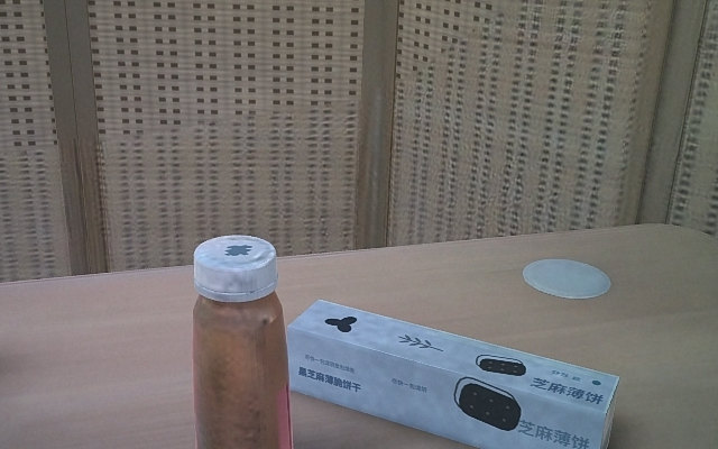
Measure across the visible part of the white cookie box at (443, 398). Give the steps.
Physical span ~ 6.4 cm
Opposite edges: (435, 434), (460, 335)
Span in pixels = sqrt((460 - 435)**2 + (434 - 335)**2) = 102 px
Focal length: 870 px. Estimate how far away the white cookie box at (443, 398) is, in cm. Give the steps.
Distance from the camera = focal length * physical span / span in pixels = 870 * 6.4 / 102 = 54.6 cm
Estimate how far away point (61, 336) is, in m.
0.64
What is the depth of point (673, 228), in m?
0.88
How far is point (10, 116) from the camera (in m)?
1.41
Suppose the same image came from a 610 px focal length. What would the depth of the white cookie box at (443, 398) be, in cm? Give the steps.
Distance from the camera = focal length * physical span / span in pixels = 610 * 6.4 / 102 = 38.3 cm
